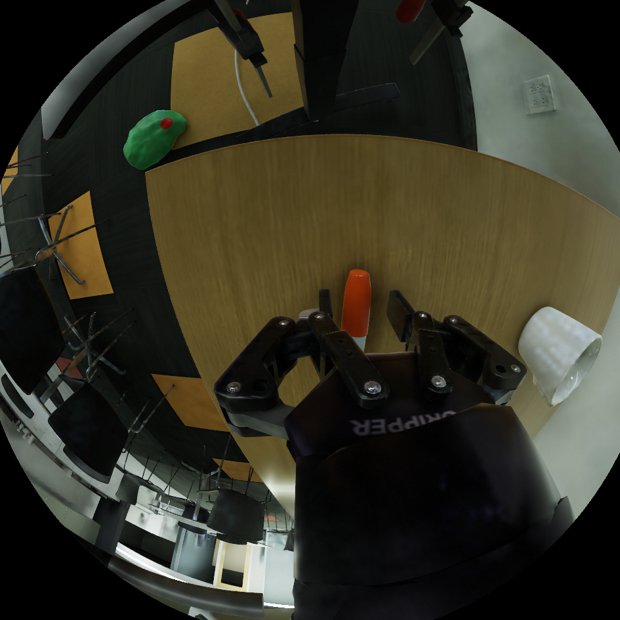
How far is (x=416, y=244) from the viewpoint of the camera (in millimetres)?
161

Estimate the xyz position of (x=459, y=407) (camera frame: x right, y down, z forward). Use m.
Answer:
(0.053, 0.035, 0.067)

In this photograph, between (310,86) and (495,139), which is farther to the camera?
(495,139)

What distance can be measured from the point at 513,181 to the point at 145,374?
6.233 feet

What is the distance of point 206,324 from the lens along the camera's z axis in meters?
0.200

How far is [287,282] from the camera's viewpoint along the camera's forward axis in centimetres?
17.9

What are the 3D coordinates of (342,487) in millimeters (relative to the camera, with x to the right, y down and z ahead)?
(6, 36, 37)

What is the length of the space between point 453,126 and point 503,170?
901 mm

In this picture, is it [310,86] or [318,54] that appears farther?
[310,86]

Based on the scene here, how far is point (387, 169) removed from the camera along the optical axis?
13.6 cm

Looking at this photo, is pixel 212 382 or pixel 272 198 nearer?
pixel 272 198

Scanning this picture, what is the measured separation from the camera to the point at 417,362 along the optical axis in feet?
0.299

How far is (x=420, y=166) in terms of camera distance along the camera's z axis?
0.132 metres

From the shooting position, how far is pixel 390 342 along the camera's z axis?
204 mm

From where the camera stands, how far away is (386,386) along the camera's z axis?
0.238 feet

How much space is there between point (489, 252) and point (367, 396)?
0.184 m

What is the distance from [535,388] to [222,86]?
130.3 cm

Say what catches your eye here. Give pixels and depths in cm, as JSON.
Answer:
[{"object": "chair", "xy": [58, 346], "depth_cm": 57.5}, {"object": "white cup", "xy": [558, 353], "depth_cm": 13.4}]
